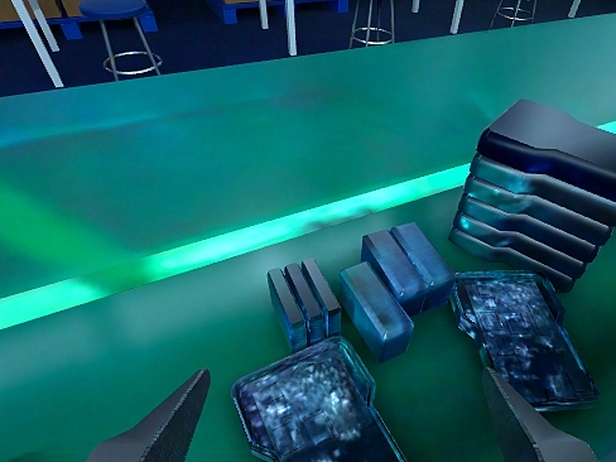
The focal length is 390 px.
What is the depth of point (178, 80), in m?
0.717
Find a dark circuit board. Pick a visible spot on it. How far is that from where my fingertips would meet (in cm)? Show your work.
Where the fingertips would meet: at (347, 361), depth ≈ 13.0 cm
Dark circuit board: at (538, 349), depth ≈ 35.1 cm
Ahead = object depth - fingertip depth = 35.1 - 13.0 = 22.1 cm
Right of the fingertips ≈ 16.6 cm
Down from the fingertips ≈ 4.1 cm
Distance = √(ahead² + right² + down²) = √(22.1² + 16.6² + 4.1²) = 27.9 cm
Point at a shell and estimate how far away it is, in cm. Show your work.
Pixel: (574, 269)
Edges: (453, 219), (585, 271)
Size in the image = √((585 - 453)² + (271 - 219)²) = 142 px
Physical size ≈ 14.2 cm
Depth = focal length · physical size / size in the image = 390 · 14.2 / 142 = 39.0 cm
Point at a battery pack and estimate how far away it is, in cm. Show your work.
Pixel: (389, 319)
Edges: (348, 267), (402, 354)
Size in the image = √((402 - 348)² + (354 - 267)²) = 102 px
Physical size ≈ 9.4 cm
Depth = focal length · physical size / size in the image = 390 · 9.4 / 102 = 35.9 cm
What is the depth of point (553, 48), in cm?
94.5
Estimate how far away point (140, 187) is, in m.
0.505
